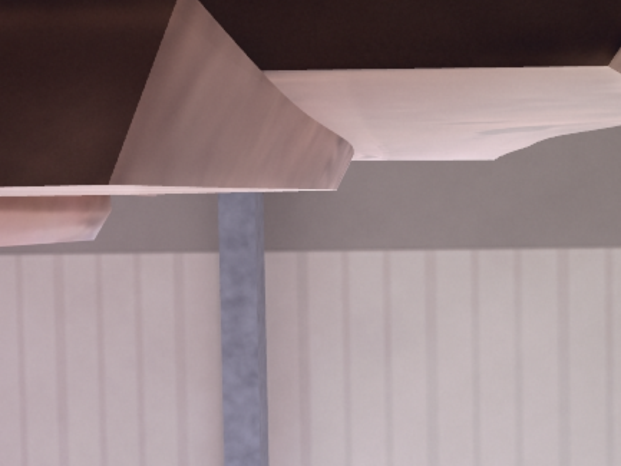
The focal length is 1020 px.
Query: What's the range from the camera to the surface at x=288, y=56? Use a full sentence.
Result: Relative to the camera, the surface at x=288, y=56 sits at a depth of 18 centimeters.
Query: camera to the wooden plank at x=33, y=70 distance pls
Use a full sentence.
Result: From the viewpoint of this photo, the wooden plank at x=33, y=70 is 11 centimeters away.
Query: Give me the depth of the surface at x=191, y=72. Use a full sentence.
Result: Measured from the camera, the surface at x=191, y=72 is 12 centimeters away.
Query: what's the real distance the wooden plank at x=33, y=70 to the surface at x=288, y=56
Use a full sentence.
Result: The segment joining the wooden plank at x=33, y=70 and the surface at x=288, y=56 has a length of 8 centimeters.
